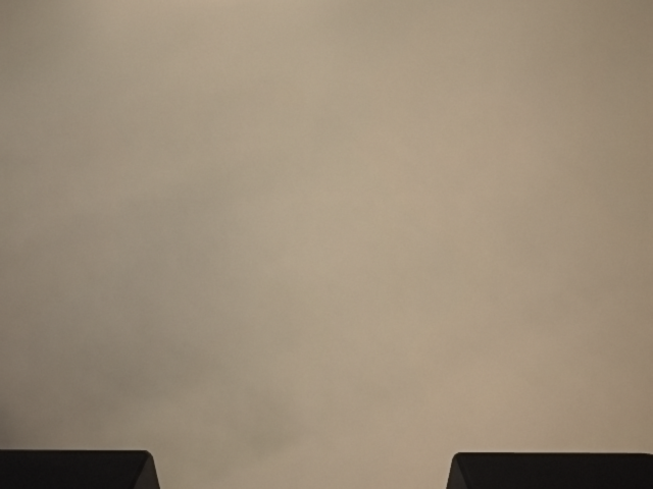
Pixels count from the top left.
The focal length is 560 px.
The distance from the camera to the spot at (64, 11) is 0.426 meters.
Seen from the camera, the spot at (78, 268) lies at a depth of 0.355 meters.
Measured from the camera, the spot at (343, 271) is 0.358 meters away.
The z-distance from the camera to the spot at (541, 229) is 0.370 meters.
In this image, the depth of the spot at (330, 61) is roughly 0.414 meters.
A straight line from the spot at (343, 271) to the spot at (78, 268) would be 0.168 meters long.
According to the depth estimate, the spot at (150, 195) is 0.374 meters from the camera.
